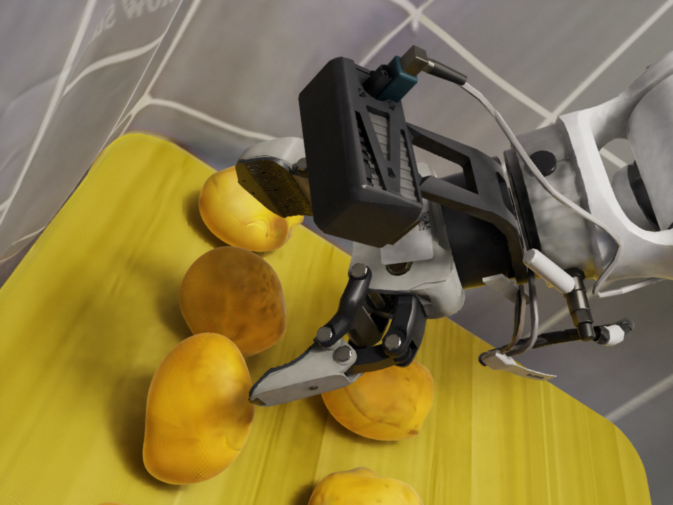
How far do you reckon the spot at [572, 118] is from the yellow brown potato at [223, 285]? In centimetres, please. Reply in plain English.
They're about 24.9 cm apart.

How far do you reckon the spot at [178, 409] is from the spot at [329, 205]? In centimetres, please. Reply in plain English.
They're about 19.4 cm apart.

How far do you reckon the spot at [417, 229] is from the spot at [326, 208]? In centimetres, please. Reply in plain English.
They're about 10.4 cm apart.

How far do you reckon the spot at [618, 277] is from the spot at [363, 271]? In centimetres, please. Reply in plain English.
They're about 11.7 cm apart.

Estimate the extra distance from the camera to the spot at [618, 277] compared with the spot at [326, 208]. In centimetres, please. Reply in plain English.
The gap is 8.2 cm.

